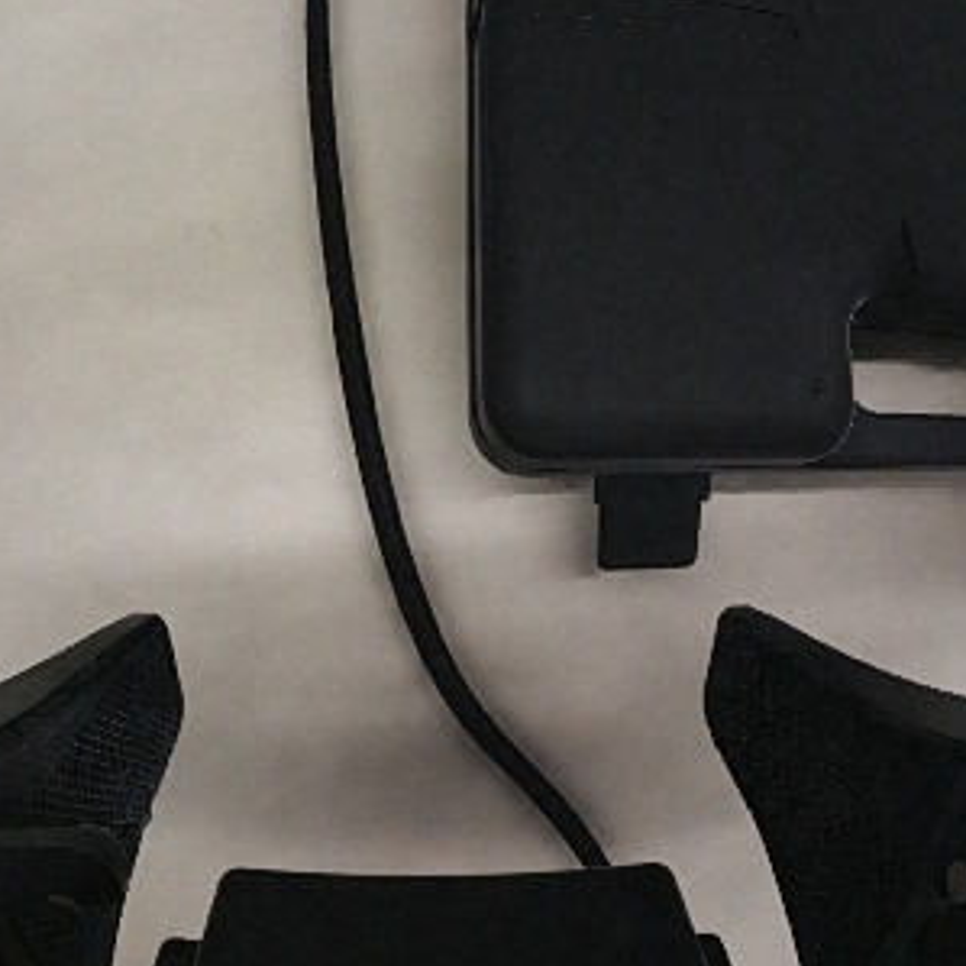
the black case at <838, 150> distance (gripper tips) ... 14.4 centimeters
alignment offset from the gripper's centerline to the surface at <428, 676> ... 0.4 centimeters left; 3.9 centimeters down
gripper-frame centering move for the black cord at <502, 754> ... 1.5 centimeters right; 5.5 centimeters down
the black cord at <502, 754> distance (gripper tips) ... 7.2 centimeters
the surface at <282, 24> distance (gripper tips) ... 21.0 centimeters
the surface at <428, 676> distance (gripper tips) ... 7.0 centimeters
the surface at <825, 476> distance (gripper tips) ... 13.7 centimeters
